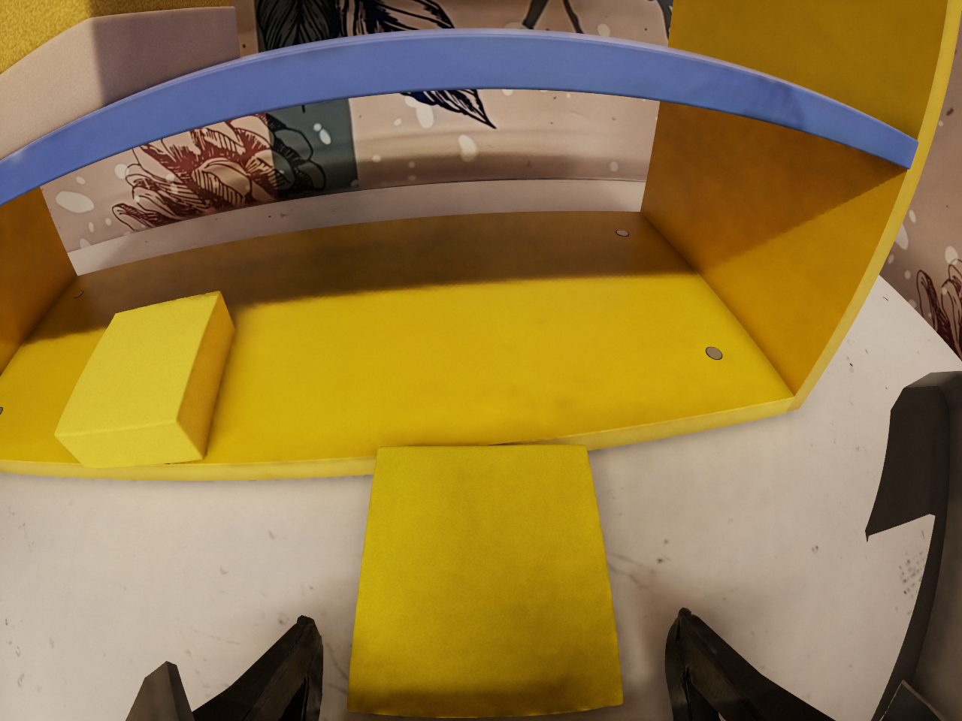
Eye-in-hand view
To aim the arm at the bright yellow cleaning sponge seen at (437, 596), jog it 15 mm left and 6 mm up.
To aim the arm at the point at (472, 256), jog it 9 mm left and 66 mm up.
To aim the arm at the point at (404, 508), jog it 26 mm left and 16 mm up.
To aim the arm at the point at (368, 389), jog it 51 mm left and 25 mm up.
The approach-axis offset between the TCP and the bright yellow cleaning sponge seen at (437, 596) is 13 mm.
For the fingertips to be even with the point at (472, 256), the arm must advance 202 mm.
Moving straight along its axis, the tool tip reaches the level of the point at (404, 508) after 38 mm.
